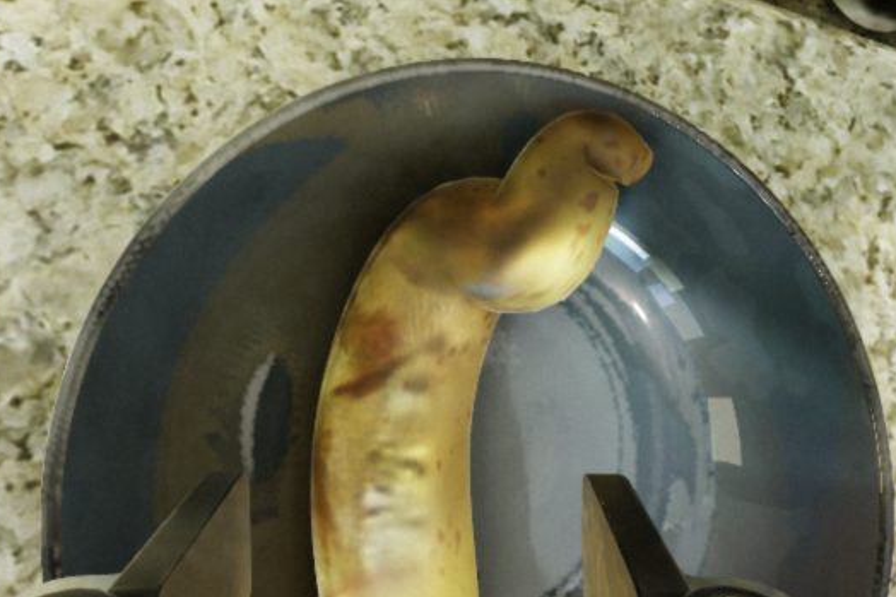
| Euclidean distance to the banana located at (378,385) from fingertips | 59 millimetres |
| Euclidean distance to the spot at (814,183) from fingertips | 203 millimetres |
